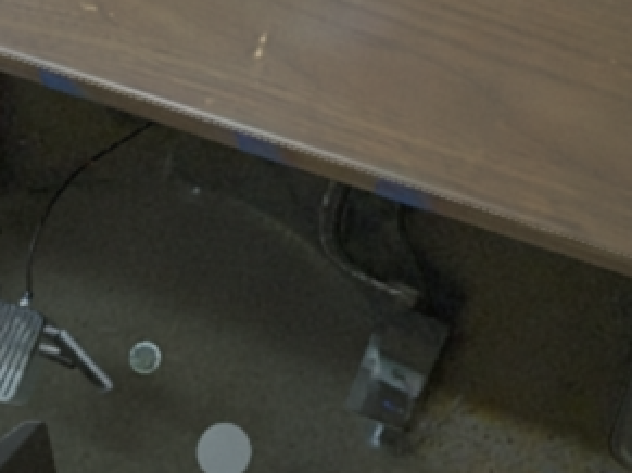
Q: The surface at [27, 237]: less than 9.5 ft from camera?
1) No 2) Yes
A: 2
Q: Am I right that the surface at [216, 155] is closer to the camera than the surface at [526, 48], or not?
1) No 2) Yes
A: 1
Q: How far away from the viewer does the surface at [142, 174] sit?
1) 2.2 ft 2) 4.2 ft
A: 2
Q: How far is the surface at [459, 428] from me, looking through this camera?
1) 1.3 ft 2) 3.8 ft 3) 6.5 ft 4) 2.2 ft
A: 2
Q: Looking at this photo, what's the depth of the surface at [576, 322]?
1) 1.9 ft 2) 8.2 ft 3) 3.9 ft
A: 3
Q: depth from camera for the surface at [235, 113]
1) 5.1 ft 2) 1.2 ft 3) 2.4 ft
A: 2
